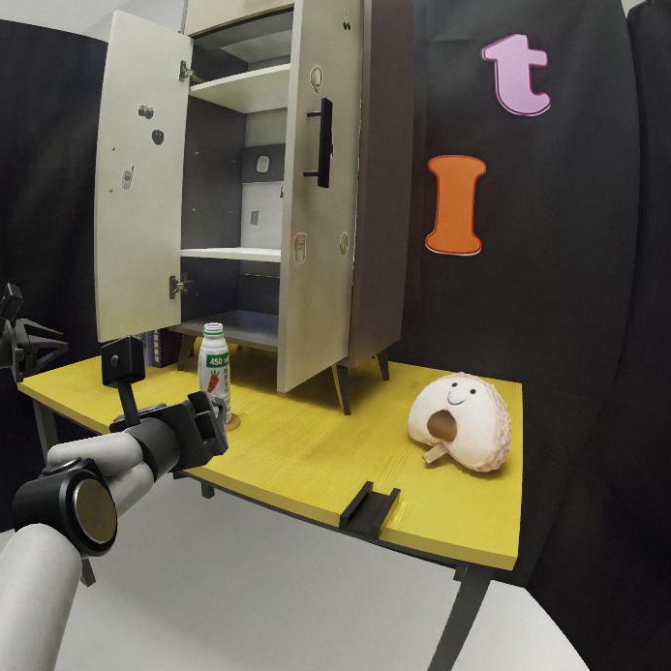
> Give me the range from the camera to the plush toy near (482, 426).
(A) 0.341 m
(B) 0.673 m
(B)
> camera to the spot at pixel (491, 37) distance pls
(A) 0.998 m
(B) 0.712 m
(A)
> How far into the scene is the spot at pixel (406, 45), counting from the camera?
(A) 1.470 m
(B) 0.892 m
(B)
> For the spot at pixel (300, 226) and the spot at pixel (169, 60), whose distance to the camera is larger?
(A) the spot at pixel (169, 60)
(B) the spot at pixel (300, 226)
(A)
